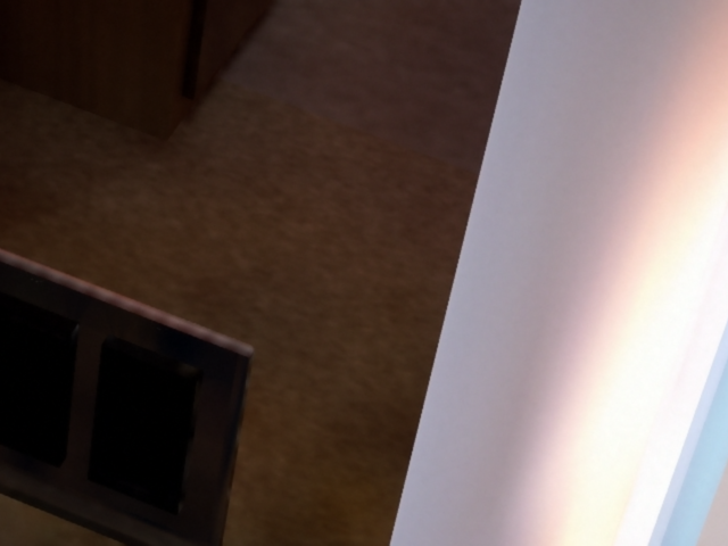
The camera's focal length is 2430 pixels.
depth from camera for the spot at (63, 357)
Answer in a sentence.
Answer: The distance between the camera and the spot at (63, 357) comes out to 0.8 metres.
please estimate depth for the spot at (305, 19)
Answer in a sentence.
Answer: Along the camera's viewing axis, the spot at (305, 19) is 3.0 metres out.
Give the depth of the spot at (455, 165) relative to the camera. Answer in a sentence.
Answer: The spot at (455, 165) has a depth from the camera of 2.8 metres.
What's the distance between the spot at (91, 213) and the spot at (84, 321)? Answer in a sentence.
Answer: The distance from the spot at (91, 213) to the spot at (84, 321) is 1.9 metres.
